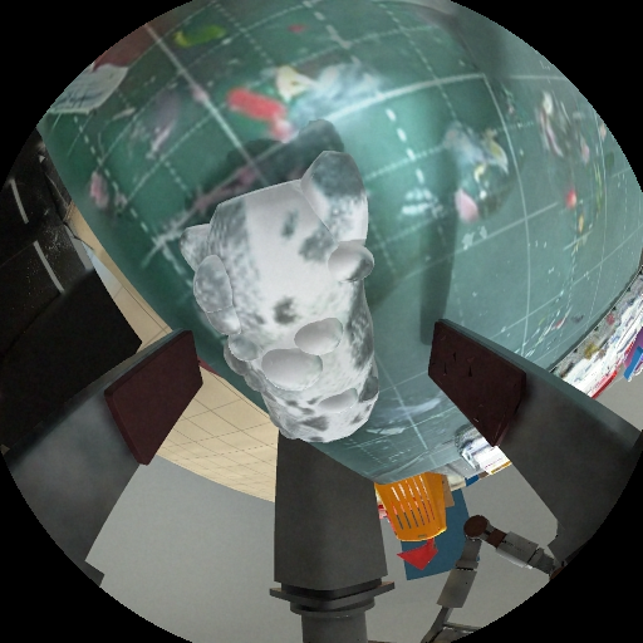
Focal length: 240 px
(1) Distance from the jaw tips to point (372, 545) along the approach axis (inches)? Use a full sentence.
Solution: For the fingertips to be even with point (372, 545), the arm must advance 3 inches.
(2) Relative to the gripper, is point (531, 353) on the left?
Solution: No
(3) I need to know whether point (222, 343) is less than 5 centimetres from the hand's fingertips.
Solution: Yes
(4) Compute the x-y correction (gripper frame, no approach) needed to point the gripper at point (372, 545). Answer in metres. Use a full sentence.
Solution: The alignment correction needed for point (372, 545) in the tool frame is 0.09 metres to the right and 0.38 metres down.
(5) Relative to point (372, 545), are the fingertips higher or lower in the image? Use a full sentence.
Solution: The fingertips are higher in the image.
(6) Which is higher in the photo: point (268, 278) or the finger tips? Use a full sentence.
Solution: In the photo, point (268, 278) appears higher than the finger tips.
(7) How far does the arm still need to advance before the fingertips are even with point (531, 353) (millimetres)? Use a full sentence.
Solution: The forward offset of point (531, 353) from the gripper's fingertips along the tool axis is 12 millimetres.
